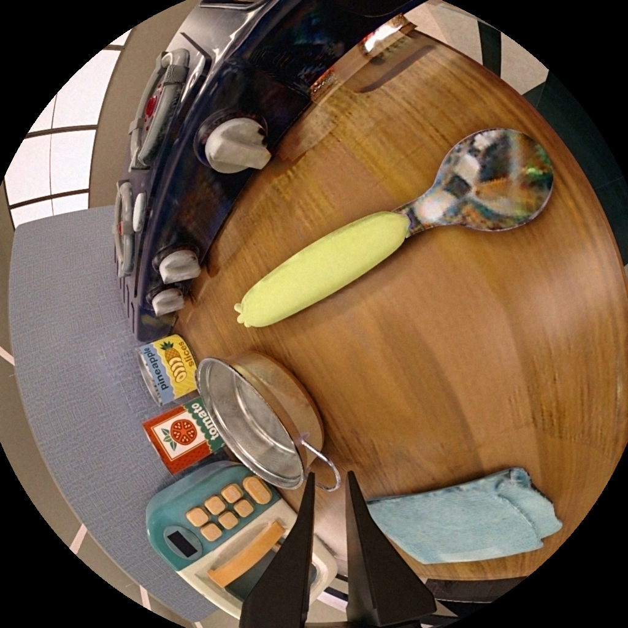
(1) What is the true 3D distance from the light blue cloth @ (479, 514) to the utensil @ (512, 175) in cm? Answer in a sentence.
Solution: A straight line from the light blue cloth @ (479, 514) to the utensil @ (512, 175) would be 15.2 centimeters long.
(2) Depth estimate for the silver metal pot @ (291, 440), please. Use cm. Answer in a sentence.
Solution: From where the picture was taken, the silver metal pot @ (291, 440) is about 9.7 centimeters away.
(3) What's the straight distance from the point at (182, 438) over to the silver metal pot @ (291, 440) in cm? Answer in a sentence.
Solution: As the crow flies, the point at (182, 438) to the silver metal pot @ (291, 440) is 15.6 centimeters.
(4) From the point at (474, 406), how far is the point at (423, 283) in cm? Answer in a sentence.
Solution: Measured in 3D, the distance from the point at (474, 406) to the point at (423, 283) is 5.5 centimeters.
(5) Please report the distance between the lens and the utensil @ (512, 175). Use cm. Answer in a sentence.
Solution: In camera coordinates, the utensil @ (512, 175) has a depth of 4.2 centimeters.
